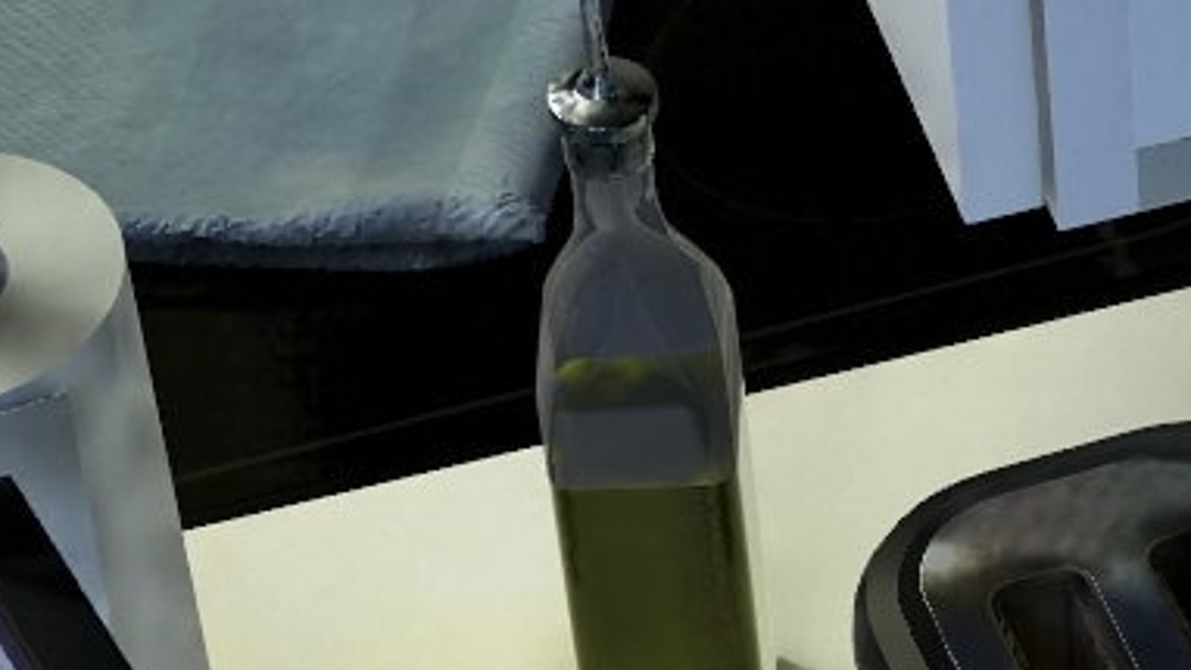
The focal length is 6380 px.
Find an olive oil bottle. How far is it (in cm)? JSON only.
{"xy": [622, 437], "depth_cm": 187.2}
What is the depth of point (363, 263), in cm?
215.4
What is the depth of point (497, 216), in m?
2.13
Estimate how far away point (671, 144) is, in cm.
218.9
